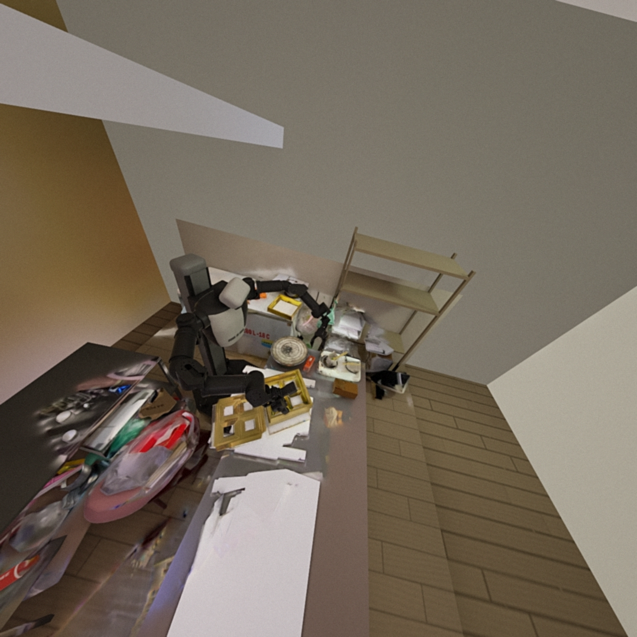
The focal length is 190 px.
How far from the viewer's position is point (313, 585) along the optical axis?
0.77 meters

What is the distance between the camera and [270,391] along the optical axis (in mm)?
832

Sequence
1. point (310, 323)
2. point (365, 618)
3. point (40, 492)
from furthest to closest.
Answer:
1. point (310, 323)
2. point (40, 492)
3. point (365, 618)

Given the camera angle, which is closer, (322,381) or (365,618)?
(365,618)

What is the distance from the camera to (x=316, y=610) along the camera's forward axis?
0.73 meters

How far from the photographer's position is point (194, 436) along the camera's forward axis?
1.25 metres

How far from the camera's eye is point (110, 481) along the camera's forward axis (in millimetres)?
944

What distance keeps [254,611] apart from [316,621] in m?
0.24

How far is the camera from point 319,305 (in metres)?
1.44

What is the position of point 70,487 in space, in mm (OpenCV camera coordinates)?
(-1258, 860, 969)

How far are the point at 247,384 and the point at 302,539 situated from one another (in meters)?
0.75

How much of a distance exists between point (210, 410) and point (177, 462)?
477 millimetres

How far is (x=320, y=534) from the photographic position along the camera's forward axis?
87.8cm

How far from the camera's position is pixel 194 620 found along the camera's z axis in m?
0.66

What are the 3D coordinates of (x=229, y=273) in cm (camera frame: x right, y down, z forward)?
(-105.0, -52.3, 224.3)

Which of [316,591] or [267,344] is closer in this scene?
[316,591]

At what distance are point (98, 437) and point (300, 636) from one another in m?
1.35
